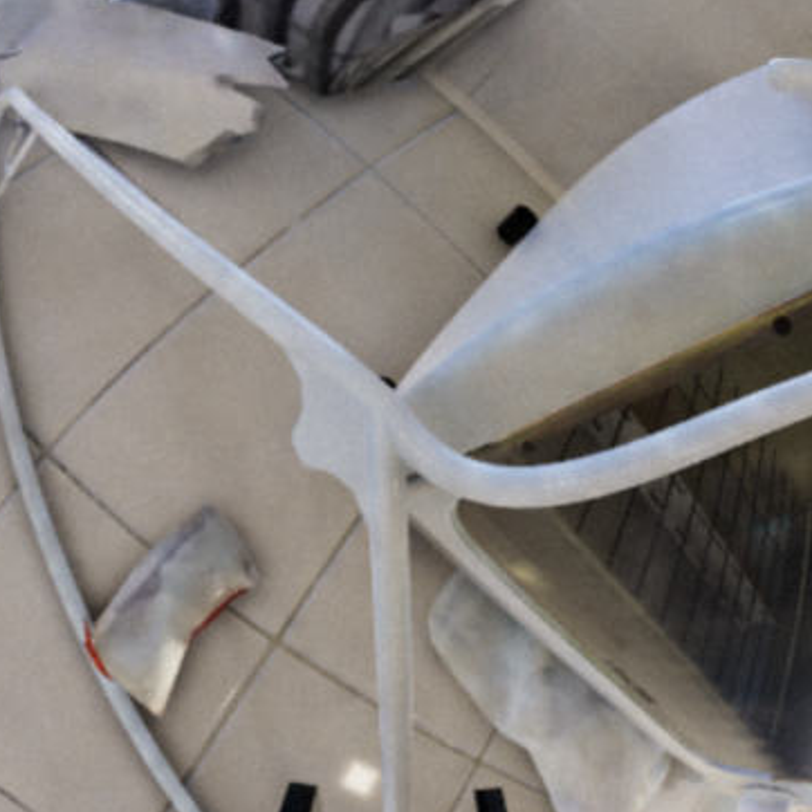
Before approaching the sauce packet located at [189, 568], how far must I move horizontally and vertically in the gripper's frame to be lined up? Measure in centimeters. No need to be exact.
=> Move the gripper 7 cm to the left and 4 cm up.
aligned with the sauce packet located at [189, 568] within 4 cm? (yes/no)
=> No.
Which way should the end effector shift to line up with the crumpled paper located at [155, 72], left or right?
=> Left, judging by the image.
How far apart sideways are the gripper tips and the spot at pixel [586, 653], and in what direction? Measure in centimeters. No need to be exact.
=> That's 8 cm to the right.
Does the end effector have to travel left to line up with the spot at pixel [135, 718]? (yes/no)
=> Yes.
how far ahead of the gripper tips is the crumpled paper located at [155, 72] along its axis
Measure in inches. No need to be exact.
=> 4 in in the pointing direction.
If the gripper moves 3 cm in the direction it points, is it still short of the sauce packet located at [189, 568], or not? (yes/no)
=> Yes.
